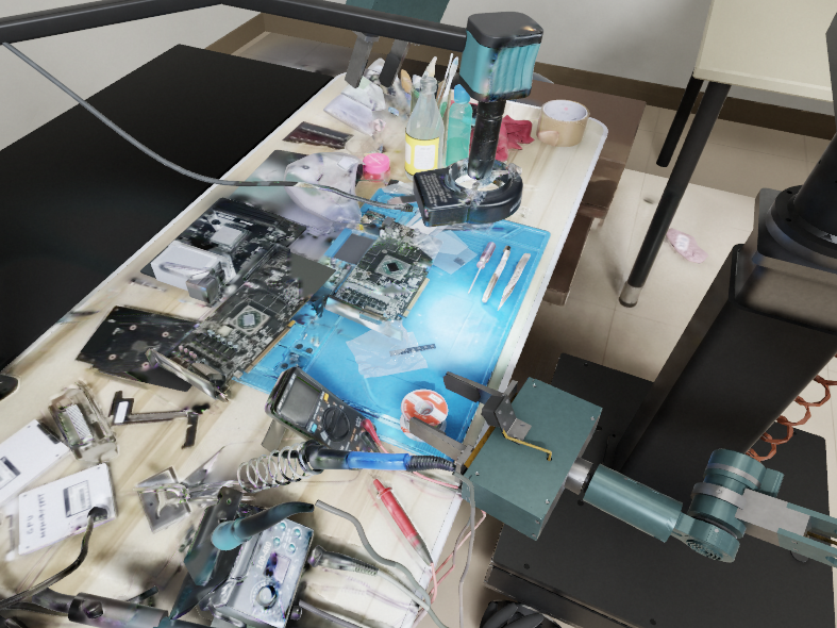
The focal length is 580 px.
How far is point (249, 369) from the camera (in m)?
0.730
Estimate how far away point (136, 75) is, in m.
1.390
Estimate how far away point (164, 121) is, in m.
1.239
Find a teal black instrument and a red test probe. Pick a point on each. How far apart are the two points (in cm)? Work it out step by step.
Teal black instrument: at (444, 202), depth ≈ 62.0 cm
Red test probe: at (400, 519), depth ≈ 60.2 cm
Difference in the image plane ≈ 33.5 cm
Depth difference = 62.0 − 60.2 = 1.8 cm
Total distance = √(difference in the image plane² + depth difference²) = √(33.5² + 1.8²) = 33.5 cm
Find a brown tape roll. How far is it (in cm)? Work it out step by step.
Pixel: (553, 131)
Edge pixels: (539, 117), (585, 129)
Span in the image = √((585 − 539)² + (129 − 117)²) = 48 px
True span ≈ 8.8 cm
Depth = focal length × true span / span in the image = 580 × 8.8 / 48 = 106.3 cm
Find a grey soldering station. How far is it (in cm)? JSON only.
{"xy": [222, 593], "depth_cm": 51.0}
